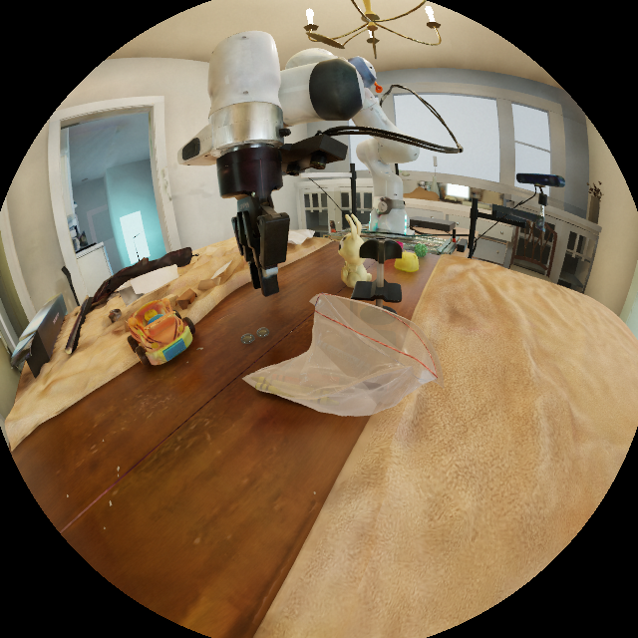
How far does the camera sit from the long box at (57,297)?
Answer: 399 millimeters
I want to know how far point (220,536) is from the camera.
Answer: 100 millimeters
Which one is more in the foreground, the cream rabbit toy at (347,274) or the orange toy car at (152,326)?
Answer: the orange toy car
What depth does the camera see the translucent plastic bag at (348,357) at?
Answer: 194 millimeters
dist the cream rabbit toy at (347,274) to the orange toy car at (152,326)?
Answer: 323 millimeters
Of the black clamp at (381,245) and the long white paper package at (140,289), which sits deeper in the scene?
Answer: the long white paper package
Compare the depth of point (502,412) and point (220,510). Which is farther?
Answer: point (502,412)
